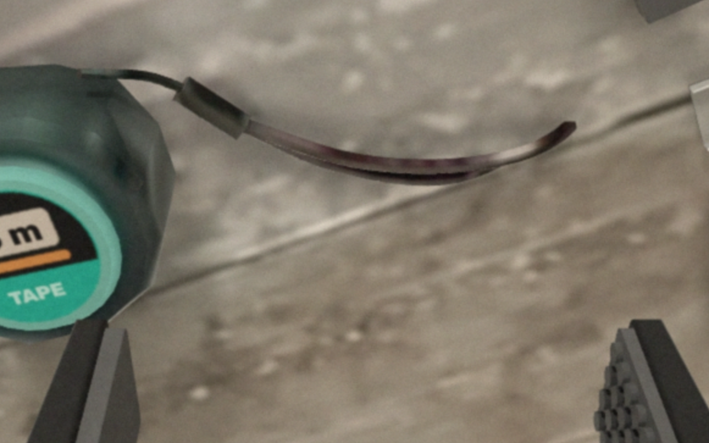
### Find the depth of the spot at pixel column 251, row 123.
[A] 0.257 m
[B] 0.532 m
[C] 0.124 m
A

### What's the depth to the spot at pixel column 99, row 222?
[A] 0.226 m
[B] 1.244 m
[C] 0.399 m
[D] 0.704 m
A

### Q: distance between the spot at pixel column 77, row 245 and the spot at pixel column 136, row 139?
[A] 0.055 m
[B] 0.009 m
[C] 0.016 m
[D] 0.030 m
D

### Measured from the camera, is the spot at pixel column 84, row 355 farther than the spot at pixel column 112, row 197?
[A] Yes
[B] No
B

### the camera and the spot at pixel column 136, row 139 less than 0.1 m apart?
[A] No
[B] Yes
A

### How far from the camera would you say the spot at pixel column 77, row 245 is?
[A] 0.228 m
[B] 0.113 m
[C] 0.460 m
A

### Measure the straight-line distance from the spot at pixel column 251, row 123 to the spot at pixel column 145, row 232.
[A] 0.045 m
[B] 0.083 m
[C] 0.024 m
[D] 0.153 m
A

